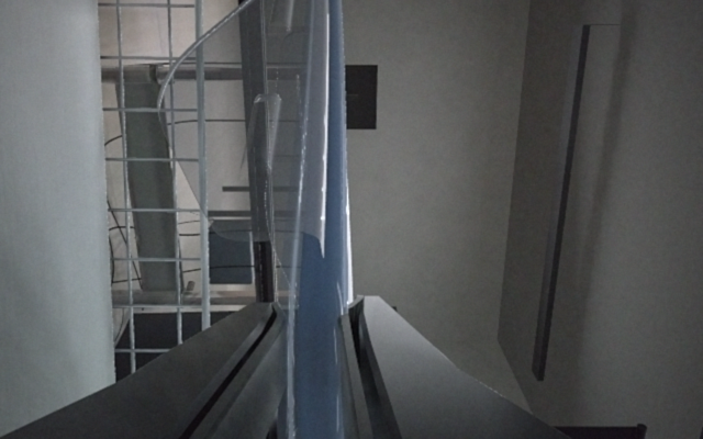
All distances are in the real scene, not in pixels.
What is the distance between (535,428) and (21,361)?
0.726ft

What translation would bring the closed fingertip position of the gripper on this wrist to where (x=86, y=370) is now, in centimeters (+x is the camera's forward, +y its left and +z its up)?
(17.3, 12.0, -5.1)

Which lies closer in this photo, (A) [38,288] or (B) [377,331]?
(B) [377,331]

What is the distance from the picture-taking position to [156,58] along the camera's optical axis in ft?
0.886

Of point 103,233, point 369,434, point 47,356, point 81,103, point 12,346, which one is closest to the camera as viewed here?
point 369,434

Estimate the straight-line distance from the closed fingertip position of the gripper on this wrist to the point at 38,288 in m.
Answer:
0.180

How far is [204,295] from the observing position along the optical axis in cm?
28.3

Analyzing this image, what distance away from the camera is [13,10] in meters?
0.198

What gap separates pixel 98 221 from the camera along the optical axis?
26.6cm

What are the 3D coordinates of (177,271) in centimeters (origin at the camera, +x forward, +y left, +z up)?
(28.4, 9.1, -2.7)

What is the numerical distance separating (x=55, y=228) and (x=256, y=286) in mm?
870

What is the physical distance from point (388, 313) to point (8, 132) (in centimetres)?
18.6

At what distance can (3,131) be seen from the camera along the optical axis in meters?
0.193

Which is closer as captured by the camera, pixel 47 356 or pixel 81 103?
pixel 47 356

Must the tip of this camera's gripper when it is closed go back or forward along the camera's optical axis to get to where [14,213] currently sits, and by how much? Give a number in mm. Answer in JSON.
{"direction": "forward", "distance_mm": 119}

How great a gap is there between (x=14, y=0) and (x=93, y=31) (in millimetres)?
62

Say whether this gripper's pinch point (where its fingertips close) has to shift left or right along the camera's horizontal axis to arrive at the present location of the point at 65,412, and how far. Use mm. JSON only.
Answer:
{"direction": "left", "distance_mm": 16}

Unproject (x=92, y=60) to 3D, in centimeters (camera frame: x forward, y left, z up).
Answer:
(25.9, 12.3, 7.5)

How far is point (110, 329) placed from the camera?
11.01 inches

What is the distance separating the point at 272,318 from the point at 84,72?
0.734 feet

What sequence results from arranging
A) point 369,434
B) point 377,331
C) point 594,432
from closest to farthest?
point 369,434
point 377,331
point 594,432

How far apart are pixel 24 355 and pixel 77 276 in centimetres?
4.7

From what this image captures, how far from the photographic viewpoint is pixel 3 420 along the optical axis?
0.196 meters

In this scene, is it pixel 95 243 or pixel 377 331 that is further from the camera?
pixel 95 243

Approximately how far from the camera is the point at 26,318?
0.684 ft

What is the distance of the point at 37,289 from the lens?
0.706 feet

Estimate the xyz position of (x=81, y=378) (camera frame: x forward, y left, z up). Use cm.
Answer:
(25.1, 12.4, -7.3)
